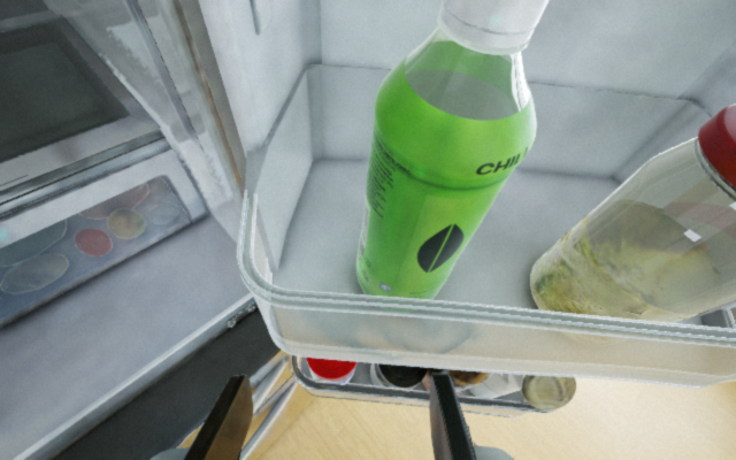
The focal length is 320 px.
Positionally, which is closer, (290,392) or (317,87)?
(317,87)

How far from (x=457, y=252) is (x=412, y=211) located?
0.048m

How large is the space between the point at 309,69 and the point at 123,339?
510 millimetres

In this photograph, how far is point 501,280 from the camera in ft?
0.855

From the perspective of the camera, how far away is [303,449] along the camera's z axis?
1.167 metres

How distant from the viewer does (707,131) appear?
0.140 meters

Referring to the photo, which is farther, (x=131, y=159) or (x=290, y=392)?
(x=290, y=392)

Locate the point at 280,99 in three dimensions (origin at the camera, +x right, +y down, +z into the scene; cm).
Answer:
(-5.6, -8.4, 20.6)

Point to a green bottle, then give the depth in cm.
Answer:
(453, 165), 10.9 cm

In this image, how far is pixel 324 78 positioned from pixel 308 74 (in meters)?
0.014

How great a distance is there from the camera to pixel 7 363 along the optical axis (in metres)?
0.463

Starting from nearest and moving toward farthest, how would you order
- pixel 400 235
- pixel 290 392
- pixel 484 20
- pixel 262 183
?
pixel 484 20 → pixel 400 235 → pixel 262 183 → pixel 290 392

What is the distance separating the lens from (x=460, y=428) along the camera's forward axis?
9.8cm

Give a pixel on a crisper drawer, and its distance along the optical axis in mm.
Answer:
(41, 242), 448 mm

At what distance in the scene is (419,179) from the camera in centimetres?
12.0

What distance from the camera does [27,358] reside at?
0.470m

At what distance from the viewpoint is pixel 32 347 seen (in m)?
0.478

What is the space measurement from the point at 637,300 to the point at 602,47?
18.5cm

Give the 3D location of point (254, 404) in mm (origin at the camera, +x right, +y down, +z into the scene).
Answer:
(-193, 297, 548)
